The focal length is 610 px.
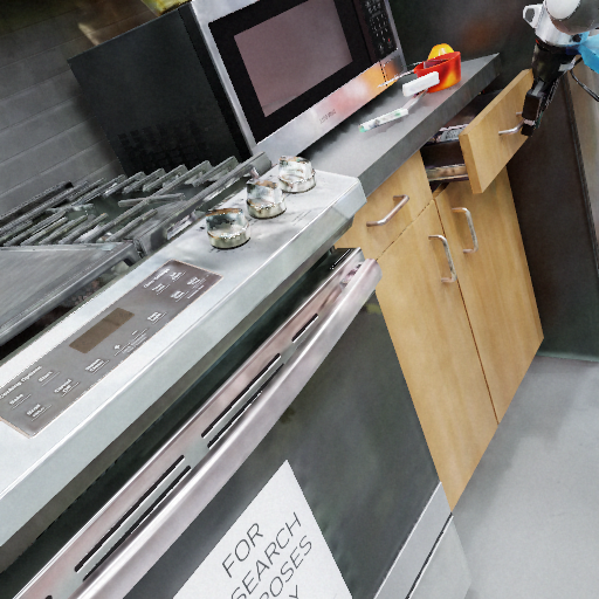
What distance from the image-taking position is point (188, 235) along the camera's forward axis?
0.732 m

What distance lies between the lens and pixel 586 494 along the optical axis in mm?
1314

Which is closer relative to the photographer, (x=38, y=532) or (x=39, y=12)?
(x=38, y=532)

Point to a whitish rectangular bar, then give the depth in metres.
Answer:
[422,84], 1.131 metres

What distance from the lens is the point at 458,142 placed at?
1121 millimetres

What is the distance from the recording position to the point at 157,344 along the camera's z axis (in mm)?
580

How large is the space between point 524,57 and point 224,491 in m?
1.087

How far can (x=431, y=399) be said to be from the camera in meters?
1.200

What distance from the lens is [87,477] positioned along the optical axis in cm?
55.2

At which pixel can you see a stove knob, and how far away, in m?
(262, 204), 0.733 m

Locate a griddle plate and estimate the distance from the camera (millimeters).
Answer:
[38,284], 708 millimeters

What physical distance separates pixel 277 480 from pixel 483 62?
0.984 metres

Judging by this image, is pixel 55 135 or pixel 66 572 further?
pixel 55 135

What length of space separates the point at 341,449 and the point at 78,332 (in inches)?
16.01

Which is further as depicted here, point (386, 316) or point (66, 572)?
point (386, 316)

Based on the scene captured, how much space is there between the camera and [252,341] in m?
0.741

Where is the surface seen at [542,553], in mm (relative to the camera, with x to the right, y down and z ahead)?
(490, 514, 1236)

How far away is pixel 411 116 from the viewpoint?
44.35 inches

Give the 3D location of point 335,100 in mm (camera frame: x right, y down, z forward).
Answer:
(68, -381, 1168)

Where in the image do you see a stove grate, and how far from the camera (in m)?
(233, 174), 0.813 m

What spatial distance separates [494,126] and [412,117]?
0.532 feet
